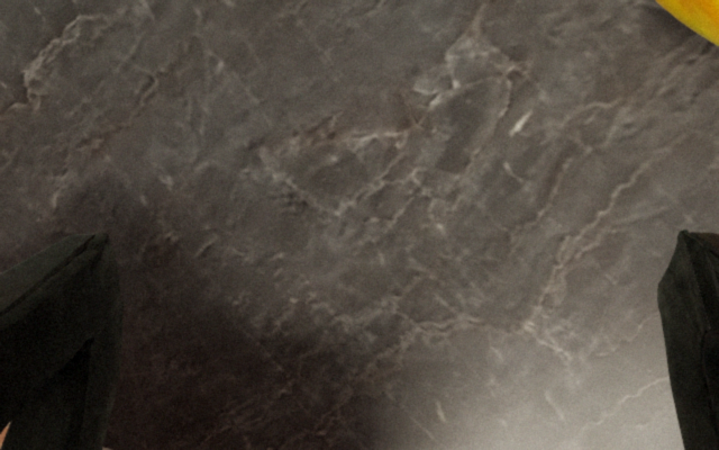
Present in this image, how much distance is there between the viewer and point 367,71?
21.7 cm

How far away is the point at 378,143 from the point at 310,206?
31 mm

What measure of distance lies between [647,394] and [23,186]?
0.221m

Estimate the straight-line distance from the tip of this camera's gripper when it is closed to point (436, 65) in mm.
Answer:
126

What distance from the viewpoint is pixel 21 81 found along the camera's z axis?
246 mm

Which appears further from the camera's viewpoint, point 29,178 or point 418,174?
point 29,178

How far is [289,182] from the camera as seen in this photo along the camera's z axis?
23.5cm

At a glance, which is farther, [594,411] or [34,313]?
[594,411]

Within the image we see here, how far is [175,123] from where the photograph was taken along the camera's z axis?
23.7cm

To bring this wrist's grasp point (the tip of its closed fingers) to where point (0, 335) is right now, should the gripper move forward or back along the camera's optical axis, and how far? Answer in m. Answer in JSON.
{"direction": "back", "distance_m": 0.034}

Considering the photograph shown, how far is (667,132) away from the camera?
0.203 meters

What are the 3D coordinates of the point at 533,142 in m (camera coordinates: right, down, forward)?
(0.050, -0.024, 0.213)

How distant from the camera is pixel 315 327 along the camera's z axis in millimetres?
249

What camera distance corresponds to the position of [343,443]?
261mm

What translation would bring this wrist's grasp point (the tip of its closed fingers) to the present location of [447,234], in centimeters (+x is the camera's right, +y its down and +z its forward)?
(2.2, -0.3, 12.8)

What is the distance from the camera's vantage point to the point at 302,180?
233mm

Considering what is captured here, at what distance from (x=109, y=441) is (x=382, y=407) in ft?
0.373

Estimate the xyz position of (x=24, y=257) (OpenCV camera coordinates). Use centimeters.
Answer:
(-12.3, 1.2, 26.9)

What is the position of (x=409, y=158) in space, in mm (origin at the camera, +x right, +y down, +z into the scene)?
(15, -20, 223)

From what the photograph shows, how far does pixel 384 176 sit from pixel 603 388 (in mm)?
96

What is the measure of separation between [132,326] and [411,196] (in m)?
0.117

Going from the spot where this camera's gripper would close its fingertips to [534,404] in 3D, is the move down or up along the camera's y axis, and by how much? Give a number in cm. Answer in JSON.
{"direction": "down", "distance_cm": 5.2}

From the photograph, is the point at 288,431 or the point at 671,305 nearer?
the point at 671,305

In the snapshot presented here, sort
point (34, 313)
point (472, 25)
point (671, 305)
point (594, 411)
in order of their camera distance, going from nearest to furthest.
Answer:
point (34, 313) < point (671, 305) < point (472, 25) < point (594, 411)

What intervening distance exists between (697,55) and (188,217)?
6.39 inches

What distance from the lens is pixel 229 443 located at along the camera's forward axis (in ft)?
0.898

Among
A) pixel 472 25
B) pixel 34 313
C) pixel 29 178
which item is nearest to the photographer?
pixel 34 313
